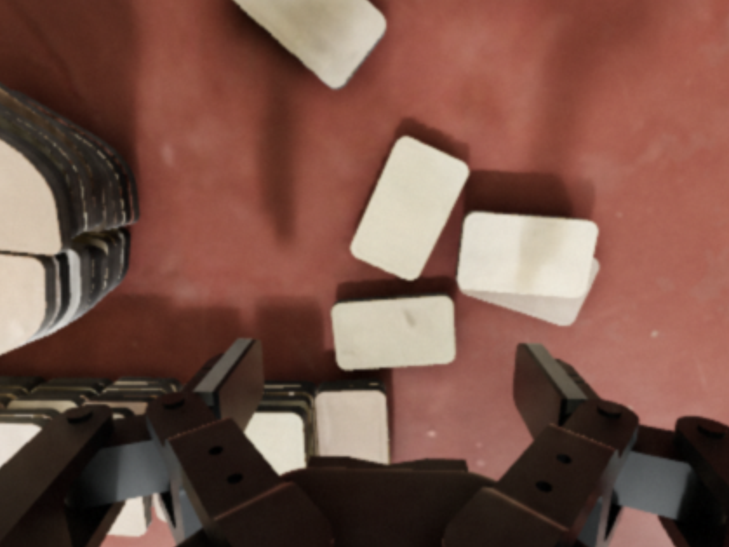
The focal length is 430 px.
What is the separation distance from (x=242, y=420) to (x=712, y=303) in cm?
18.0

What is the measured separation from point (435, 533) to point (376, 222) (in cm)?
11.1

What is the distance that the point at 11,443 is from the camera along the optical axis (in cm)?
16.2

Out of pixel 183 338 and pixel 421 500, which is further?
pixel 183 338

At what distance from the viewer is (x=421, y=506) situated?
73 millimetres

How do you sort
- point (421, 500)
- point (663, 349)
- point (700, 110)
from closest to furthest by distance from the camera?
point (421, 500)
point (700, 110)
point (663, 349)

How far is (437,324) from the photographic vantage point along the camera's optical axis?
16.9 centimetres

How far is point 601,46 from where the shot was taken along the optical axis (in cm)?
14.7

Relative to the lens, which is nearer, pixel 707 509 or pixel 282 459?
pixel 707 509

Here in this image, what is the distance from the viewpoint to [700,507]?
3.51 inches

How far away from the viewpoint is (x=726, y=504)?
0.075 meters

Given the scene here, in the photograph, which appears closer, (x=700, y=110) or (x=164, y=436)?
(x=164, y=436)

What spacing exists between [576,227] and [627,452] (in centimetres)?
8.6

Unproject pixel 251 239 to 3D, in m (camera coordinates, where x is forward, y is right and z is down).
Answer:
(0.170, -0.044, -0.013)

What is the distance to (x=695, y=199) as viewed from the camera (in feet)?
0.519

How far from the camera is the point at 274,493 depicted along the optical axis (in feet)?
0.213

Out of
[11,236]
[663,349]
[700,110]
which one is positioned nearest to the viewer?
[11,236]

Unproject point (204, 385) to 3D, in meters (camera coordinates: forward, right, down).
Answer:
(0.113, -0.041, 0.029)

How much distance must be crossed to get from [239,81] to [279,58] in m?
0.017

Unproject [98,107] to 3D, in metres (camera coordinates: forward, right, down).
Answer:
(0.160, -0.097, -0.061)

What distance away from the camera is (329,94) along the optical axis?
15.6cm

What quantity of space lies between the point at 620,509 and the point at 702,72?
14.6 cm

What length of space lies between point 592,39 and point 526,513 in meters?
0.153
